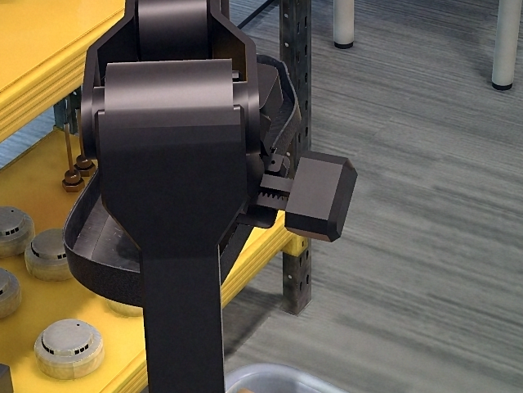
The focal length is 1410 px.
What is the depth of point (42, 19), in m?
1.69
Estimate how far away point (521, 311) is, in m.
2.41
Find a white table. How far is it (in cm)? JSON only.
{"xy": [499, 74], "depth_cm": 299.2}
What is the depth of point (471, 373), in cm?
228.6
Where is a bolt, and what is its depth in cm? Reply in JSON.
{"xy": [73, 184], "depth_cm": 233.7}
